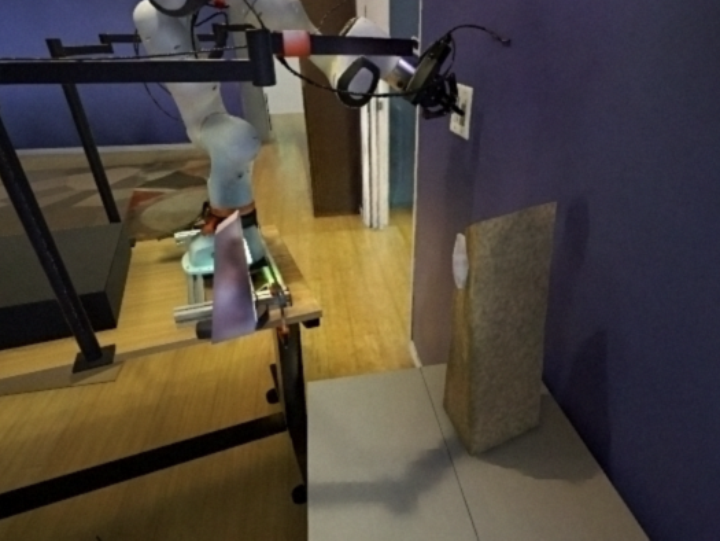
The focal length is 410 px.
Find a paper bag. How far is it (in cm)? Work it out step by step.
Location: (476, 375)
Edges: (451, 324), (544, 332)
Size in the image = sqrt((544 - 451)^2 + (332 - 324)^2) = 93 px
Physical size: about 14.9 cm
Depth = focal length * physical size / size in the image = 410 * 14.9 / 93 = 65.7 cm
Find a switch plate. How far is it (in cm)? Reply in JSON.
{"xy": [464, 91], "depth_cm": 107.1}
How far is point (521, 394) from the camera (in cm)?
67.5
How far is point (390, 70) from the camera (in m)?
0.947
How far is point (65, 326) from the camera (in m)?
0.896
